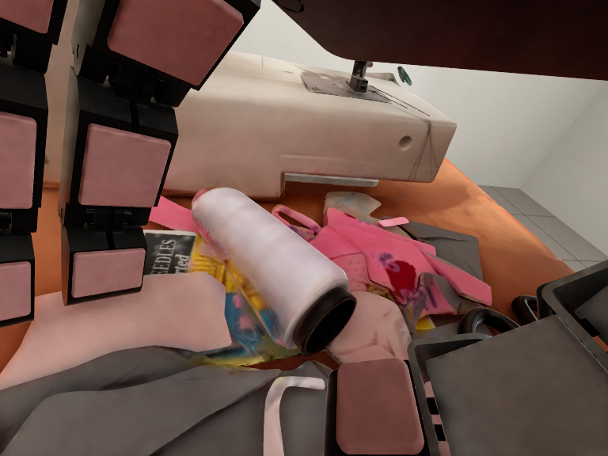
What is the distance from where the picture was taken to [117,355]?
0.345 ft

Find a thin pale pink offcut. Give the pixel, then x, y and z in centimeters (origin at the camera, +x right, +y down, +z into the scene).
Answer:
[275,390], at (-1.1, 6.4, 10.2)

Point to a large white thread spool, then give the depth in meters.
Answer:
(283,284), 0.109 meters

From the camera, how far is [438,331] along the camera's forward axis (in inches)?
5.71

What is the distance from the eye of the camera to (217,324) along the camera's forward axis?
0.416 feet

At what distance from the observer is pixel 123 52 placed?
65 millimetres

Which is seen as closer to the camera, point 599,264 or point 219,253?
point 599,264

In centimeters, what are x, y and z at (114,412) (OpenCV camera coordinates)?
(-6.3, 6.2, 8.6)

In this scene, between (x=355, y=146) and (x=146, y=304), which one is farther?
(x=355, y=146)

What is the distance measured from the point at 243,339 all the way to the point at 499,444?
0.340ft

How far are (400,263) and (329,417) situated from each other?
112 mm

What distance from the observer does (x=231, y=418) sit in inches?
3.77

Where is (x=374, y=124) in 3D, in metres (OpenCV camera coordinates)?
(0.051, -0.076, 0.190)

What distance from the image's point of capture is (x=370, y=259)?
0.165 meters

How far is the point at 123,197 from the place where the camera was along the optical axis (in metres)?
0.096

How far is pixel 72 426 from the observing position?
8.1 centimetres

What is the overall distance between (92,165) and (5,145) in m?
0.018

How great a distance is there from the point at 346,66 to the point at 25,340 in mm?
1767

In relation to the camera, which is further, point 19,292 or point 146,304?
point 146,304
